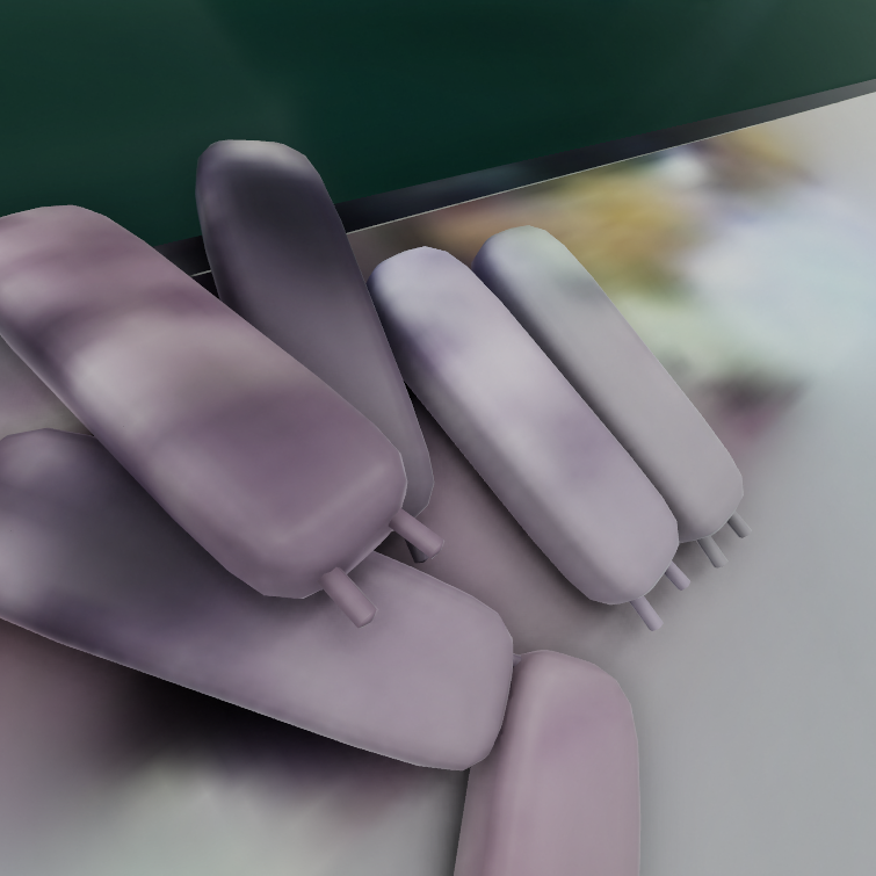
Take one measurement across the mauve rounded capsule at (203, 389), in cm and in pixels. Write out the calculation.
Real size ~ 2.9 cm
Edges: (127, 471), (259, 331)
Apparent size = sqrt((259 - 127)**2 + (471 - 331)**2) = 192 px
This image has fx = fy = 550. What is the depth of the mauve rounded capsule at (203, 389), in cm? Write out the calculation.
Depth = focal length * real size / apparent size = 550 * 2.9 / 192 = 8.3 cm
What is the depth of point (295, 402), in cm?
8.0
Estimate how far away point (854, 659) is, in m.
0.151
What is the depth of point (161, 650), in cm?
7.8
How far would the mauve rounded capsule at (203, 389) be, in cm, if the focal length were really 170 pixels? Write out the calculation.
Depth = focal length * real size / apparent size = 170 * 2.9 / 192 = 2.6 cm
